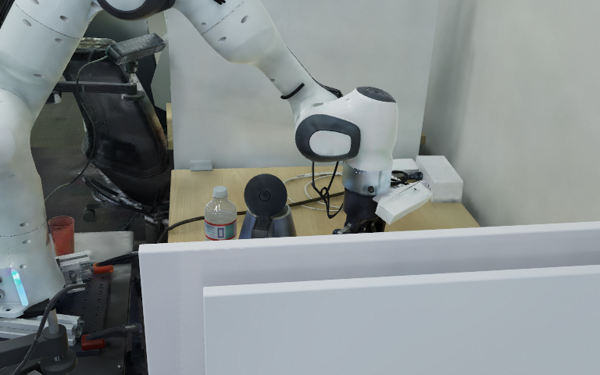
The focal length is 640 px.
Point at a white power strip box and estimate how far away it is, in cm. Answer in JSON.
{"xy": [446, 192], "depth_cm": 163.6}
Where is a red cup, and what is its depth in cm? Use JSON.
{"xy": [58, 231], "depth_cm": 136.2}
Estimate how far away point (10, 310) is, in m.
1.130
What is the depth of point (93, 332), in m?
1.173
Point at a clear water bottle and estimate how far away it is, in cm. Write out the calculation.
Position in the image: (216, 223)
Endpoints: (204, 218), (236, 217)
Apparent span = sqrt((236 - 204)^2 + (218 - 217)^2) = 32 px
Actual span: about 6.1 cm
Distance = focal length * actual span / apparent span = 640 * 6.1 / 32 = 122.0 cm
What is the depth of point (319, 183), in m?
1.721
